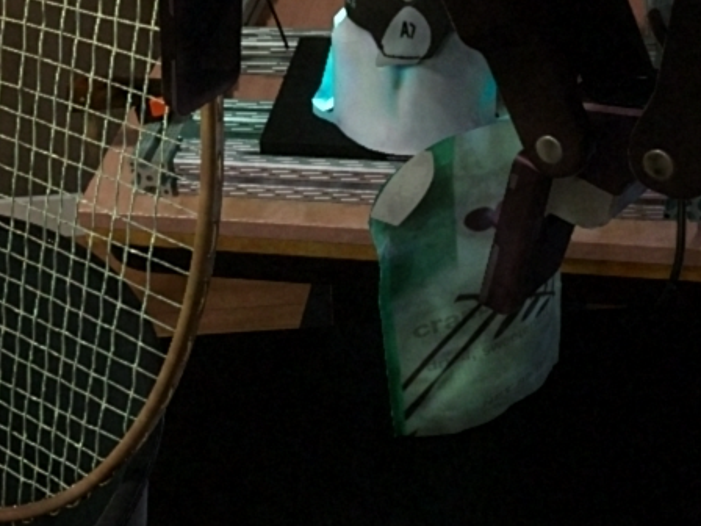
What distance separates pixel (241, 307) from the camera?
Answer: 2.01 m
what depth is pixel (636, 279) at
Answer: 0.94 m
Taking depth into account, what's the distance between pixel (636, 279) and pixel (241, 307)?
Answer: 1.17 m
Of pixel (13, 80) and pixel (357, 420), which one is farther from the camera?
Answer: Pixel (13, 80)
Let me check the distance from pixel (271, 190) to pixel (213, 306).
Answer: 1.07 m
